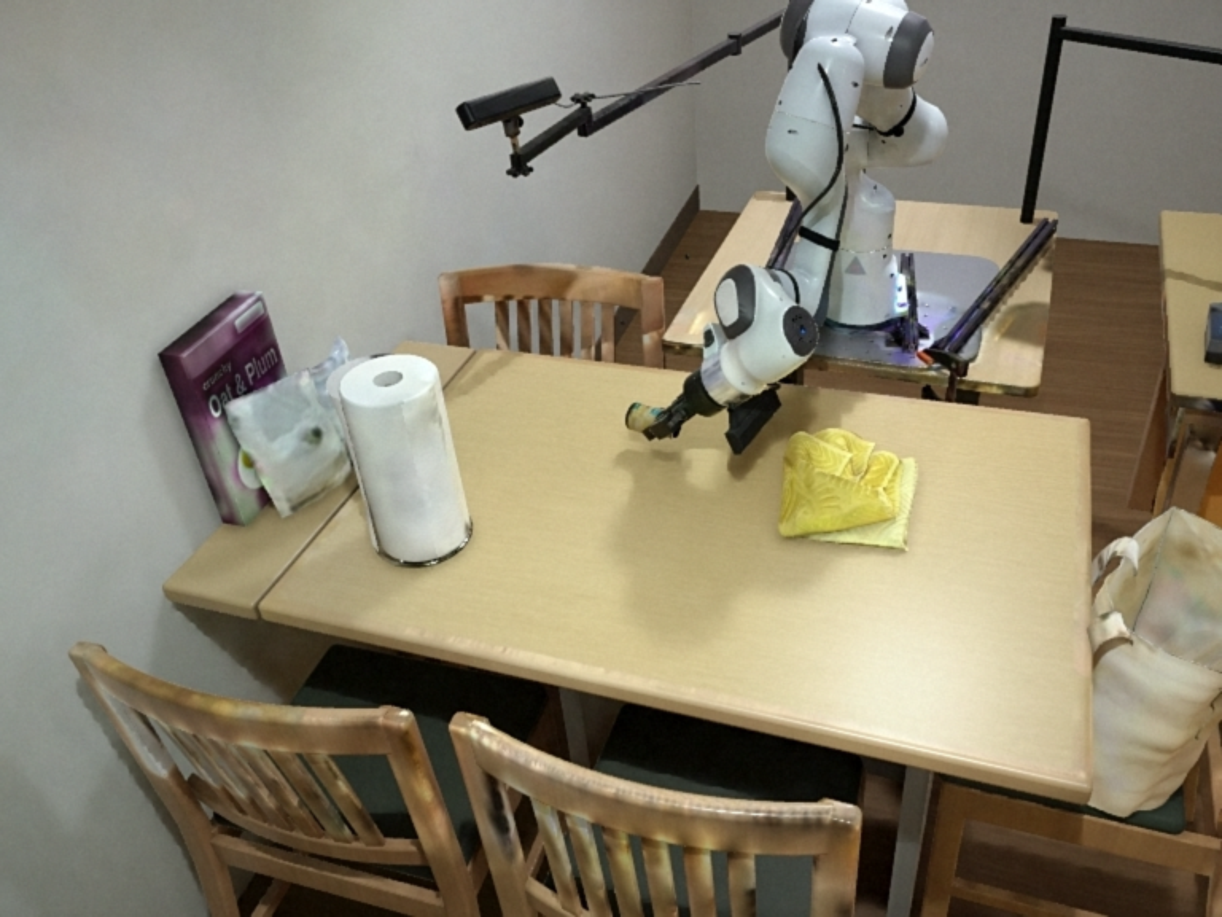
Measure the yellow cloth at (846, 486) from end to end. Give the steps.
Actual size ~ 19.6 cm
Edge pixels: (782, 479), (914, 494)
Apparent size = sqrt((914 - 782)**2 + (494 - 479)**2) = 133 px
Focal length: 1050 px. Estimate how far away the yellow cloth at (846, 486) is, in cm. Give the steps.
Depth = focal length * actual size / apparent size = 1050 * 19.6 / 133 = 154.7 cm
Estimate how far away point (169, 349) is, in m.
1.52
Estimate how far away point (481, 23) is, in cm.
236.5
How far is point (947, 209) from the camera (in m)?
2.44
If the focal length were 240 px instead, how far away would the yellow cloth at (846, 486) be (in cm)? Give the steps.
Depth = focal length * actual size / apparent size = 240 * 19.6 / 133 = 35.4 cm
